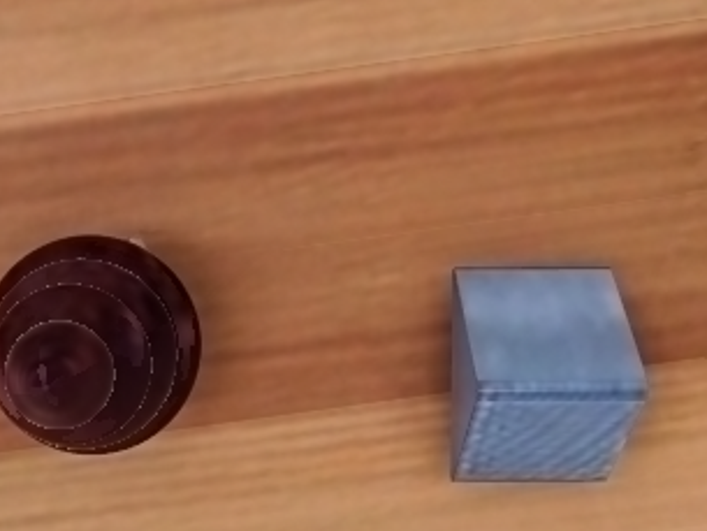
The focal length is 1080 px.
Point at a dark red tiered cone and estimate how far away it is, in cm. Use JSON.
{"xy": [66, 339], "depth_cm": 12.8}
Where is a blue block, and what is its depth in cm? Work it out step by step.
Location: (576, 411)
Endpoints: (549, 267), (549, 481)
Apparent span = 481 - 267 = 214 px
Physical span ≈ 3.9 cm
Distance = focal length × physical span / apparent span = 1080 × 3.9 / 214 = 19.7 cm
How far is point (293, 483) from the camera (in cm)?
20.1
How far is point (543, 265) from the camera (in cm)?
19.9
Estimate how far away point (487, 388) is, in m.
0.181
